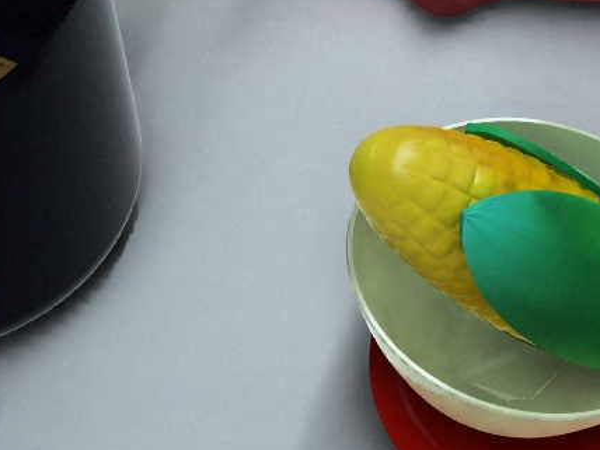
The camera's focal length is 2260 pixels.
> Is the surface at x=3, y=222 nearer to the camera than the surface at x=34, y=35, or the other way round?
surface at x=3, y=222
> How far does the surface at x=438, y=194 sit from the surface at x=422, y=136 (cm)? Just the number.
1.3
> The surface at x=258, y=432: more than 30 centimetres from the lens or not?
Yes
